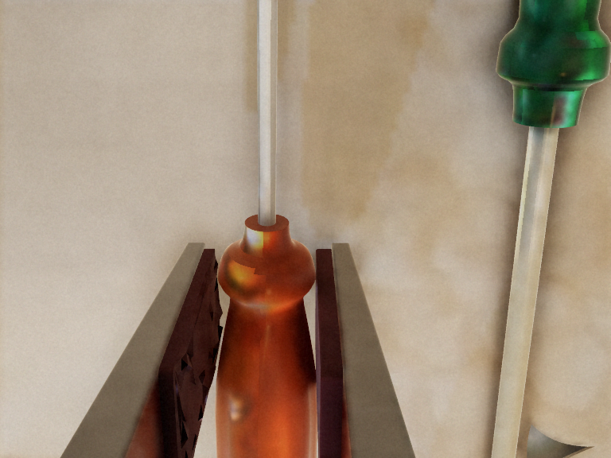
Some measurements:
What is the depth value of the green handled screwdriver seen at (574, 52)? 11.0 cm
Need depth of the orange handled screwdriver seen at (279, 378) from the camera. 11.0 cm
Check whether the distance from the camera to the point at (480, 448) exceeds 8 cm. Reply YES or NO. YES
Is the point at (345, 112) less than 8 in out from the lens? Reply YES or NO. YES
